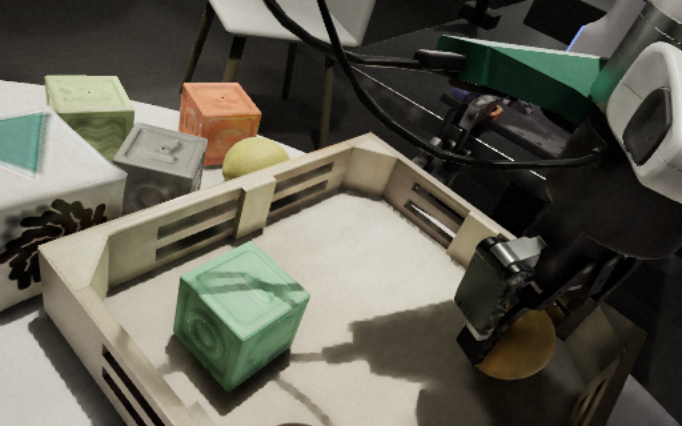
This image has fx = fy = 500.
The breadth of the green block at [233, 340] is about 2.9 inches.
